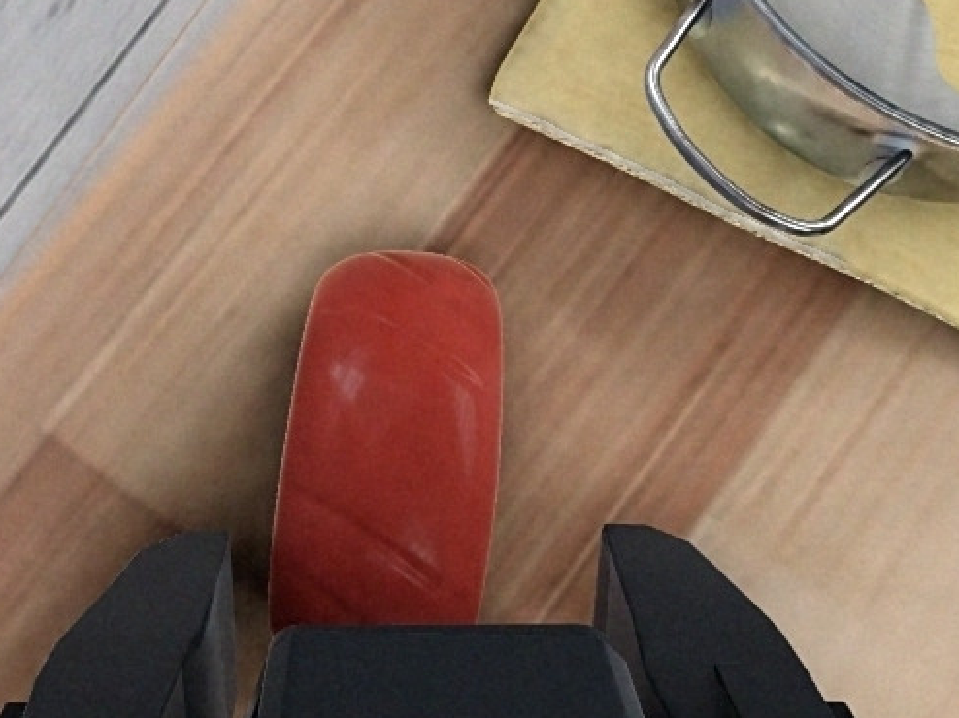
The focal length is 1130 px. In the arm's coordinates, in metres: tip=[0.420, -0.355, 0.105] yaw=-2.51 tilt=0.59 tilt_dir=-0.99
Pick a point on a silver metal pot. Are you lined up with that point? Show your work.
Silver metal pot: at (806, 61)
Going straight down, the gripper lands at: (407, 596)
Error right in the image ≈ 0.049 m
Error up in the image ≈ 0.067 m
Image right, in the arm's axes = (cos(yaw), sin(yaw)) = (cos(-2.51), sin(-2.51)) = (-0.807, -0.590)
Image up, in the arm's axes = (-sin(yaw), cos(yaw)) = (0.590, -0.807)
Move = error right · image right + error up · image up = 0.049 · (-0.807, -0.590) + 0.067 · (0.590, -0.807) = (0.000, -0.083) m
New position = tip + move = (0.420, -0.355) + (0.000, -0.083) = (0.420, -0.438) m
Distance to move = √(0.000² + (-0.083)²) = 0.083 m
Lined up (within 0.02 m)? 0.083 ≥ 0.02, so no
